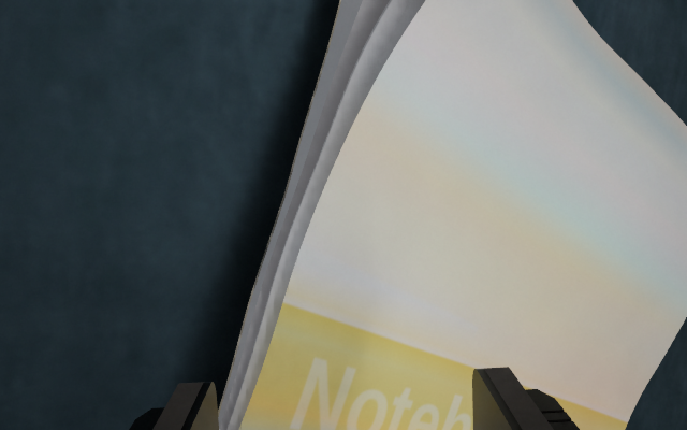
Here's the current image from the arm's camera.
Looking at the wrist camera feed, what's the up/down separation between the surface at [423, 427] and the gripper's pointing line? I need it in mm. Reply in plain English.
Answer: Approximately 29 mm down.
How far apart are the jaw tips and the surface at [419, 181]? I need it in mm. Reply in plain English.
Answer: Roughly 69 mm.
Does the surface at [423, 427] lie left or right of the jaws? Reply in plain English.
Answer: Right, no doubt.
